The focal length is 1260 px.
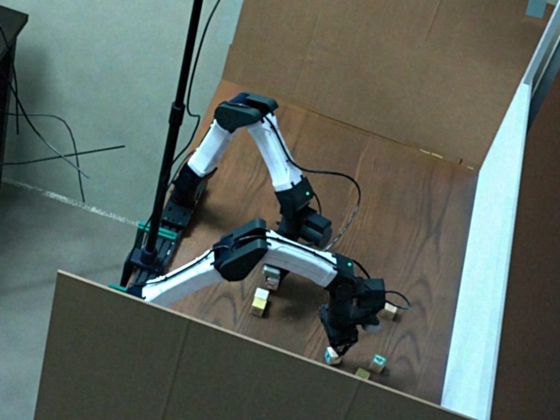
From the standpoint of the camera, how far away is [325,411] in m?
2.061

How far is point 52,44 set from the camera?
3872 millimetres

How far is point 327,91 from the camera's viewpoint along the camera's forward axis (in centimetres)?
365.8

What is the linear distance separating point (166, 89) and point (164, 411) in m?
1.873

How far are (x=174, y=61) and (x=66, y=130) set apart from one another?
1.641 feet

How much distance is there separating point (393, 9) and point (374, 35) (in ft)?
0.338

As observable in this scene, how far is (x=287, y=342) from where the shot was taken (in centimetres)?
305.0

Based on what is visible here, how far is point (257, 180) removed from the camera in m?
3.446

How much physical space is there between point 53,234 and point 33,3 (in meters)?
0.788

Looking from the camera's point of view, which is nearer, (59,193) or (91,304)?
(91,304)

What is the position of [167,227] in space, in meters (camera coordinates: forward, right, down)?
(3.209, -0.287, 0.044)

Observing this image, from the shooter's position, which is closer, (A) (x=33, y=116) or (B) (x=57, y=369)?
(B) (x=57, y=369)

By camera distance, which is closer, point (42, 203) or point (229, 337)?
point (229, 337)

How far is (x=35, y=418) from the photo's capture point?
89.41 inches

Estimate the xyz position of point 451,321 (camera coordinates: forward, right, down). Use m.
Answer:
(3.232, 0.442, 0.286)

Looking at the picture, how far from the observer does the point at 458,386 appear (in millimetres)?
2866

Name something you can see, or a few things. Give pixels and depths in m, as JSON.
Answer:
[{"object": "black cable", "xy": [194, 65], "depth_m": 2.441}]

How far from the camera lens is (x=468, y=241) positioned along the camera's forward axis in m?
3.451
